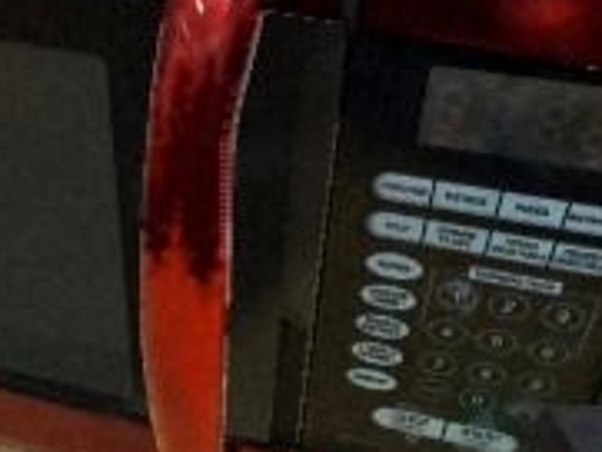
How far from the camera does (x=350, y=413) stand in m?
0.269

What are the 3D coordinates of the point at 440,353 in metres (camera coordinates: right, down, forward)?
(0.046, 0.042, 0.242)

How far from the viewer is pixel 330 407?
269 mm

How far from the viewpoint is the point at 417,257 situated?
0.720ft

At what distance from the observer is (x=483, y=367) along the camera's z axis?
241mm

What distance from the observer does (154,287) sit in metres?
0.187

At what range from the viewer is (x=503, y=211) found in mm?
204

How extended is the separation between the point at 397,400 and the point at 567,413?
0.214m

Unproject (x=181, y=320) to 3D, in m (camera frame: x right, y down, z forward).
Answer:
(-0.034, 0.025, 0.190)

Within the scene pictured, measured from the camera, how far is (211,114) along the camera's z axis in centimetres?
16.0

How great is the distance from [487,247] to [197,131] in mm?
99

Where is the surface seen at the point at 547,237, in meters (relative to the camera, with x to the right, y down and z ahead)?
(0.070, 0.003, 0.207)

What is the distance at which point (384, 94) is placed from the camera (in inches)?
7.44

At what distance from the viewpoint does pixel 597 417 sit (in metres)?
0.051
